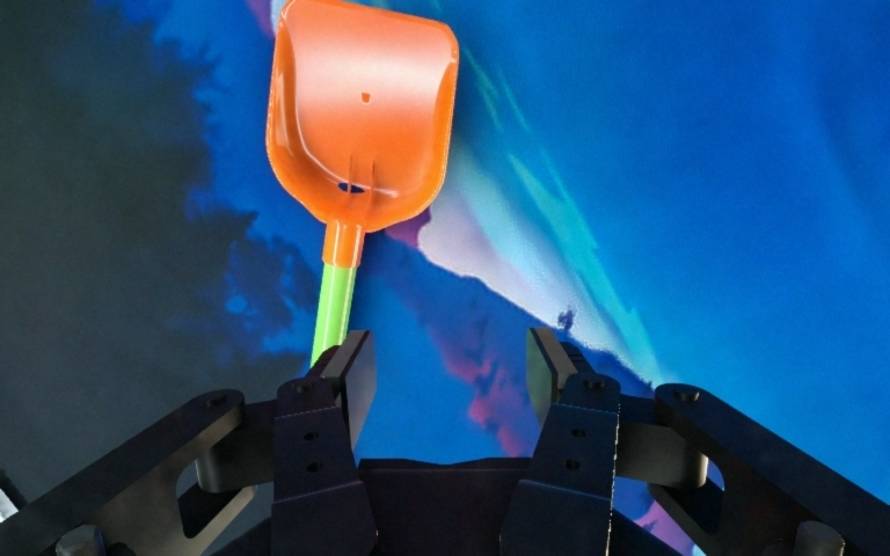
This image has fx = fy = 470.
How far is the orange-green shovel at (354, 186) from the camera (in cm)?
26.9
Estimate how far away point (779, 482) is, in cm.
7.3
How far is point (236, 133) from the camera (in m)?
0.285
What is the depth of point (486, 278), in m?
0.304
